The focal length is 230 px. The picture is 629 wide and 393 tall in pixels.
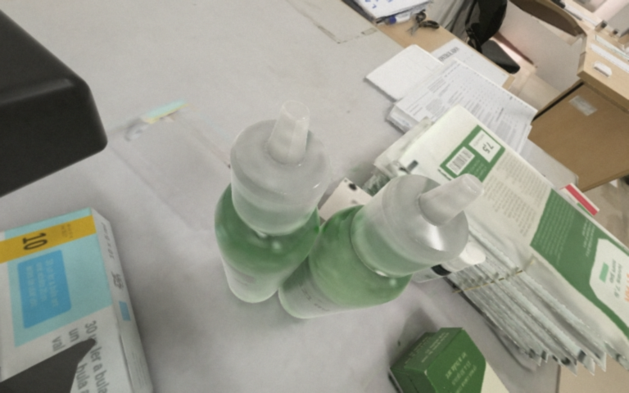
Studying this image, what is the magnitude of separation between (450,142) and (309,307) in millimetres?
204

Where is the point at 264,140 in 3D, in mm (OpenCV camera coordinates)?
(-13, -15, 61)

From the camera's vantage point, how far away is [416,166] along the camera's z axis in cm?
20.5

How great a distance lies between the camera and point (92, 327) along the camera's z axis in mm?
136

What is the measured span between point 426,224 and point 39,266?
0.221 metres

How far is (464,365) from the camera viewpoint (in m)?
0.167

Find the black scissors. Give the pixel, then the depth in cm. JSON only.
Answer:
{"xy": [418, 24], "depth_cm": 72.4}

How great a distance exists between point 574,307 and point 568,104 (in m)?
1.436

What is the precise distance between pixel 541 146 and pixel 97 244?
69.27 inches

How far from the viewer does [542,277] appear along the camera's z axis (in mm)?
186

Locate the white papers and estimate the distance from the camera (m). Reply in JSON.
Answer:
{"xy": [404, 71], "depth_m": 0.446}

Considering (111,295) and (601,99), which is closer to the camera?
(111,295)

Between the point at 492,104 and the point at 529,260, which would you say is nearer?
the point at 529,260

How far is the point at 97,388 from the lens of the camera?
4.92 inches

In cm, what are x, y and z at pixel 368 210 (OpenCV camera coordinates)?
(1.8, 0.4, 7.4)

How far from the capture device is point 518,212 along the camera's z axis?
20.7 centimetres

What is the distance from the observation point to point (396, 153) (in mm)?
215

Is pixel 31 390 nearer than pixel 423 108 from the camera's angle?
Yes

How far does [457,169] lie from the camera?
21.2 cm
